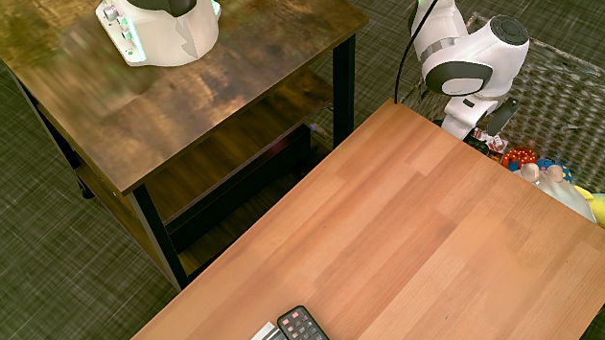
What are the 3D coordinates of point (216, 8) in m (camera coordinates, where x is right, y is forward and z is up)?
(-0.146, 1.030, 0.274)

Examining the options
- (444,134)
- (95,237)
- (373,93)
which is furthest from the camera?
(373,93)

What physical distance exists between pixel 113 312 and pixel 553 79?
3.578ft

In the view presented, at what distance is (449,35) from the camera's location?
3.420ft

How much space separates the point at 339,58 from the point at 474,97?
256mm

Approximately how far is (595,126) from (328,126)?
0.65 metres

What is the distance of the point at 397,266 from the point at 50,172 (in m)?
1.08

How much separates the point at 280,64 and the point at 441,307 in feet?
1.45

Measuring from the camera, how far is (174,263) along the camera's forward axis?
1082mm

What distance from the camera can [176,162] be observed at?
112.8 cm

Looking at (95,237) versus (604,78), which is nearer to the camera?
(604,78)

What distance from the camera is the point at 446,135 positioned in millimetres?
1004

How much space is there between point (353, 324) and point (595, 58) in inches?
50.29

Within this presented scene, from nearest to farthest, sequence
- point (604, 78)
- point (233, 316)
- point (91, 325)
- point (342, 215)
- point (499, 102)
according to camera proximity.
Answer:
point (233, 316) → point (342, 215) → point (499, 102) → point (604, 78) → point (91, 325)

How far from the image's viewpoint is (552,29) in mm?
1794

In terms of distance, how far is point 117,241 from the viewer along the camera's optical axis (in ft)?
4.83

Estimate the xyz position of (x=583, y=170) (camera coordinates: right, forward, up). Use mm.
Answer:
(651, 1414, 0)

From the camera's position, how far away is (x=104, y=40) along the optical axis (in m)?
1.01

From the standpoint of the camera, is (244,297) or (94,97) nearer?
(244,297)

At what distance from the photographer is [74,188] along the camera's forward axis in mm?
1568

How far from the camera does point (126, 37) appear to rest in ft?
3.16

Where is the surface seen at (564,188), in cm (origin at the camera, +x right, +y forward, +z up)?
(57.2, 133.3, -4.0)

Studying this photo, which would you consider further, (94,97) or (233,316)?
(94,97)
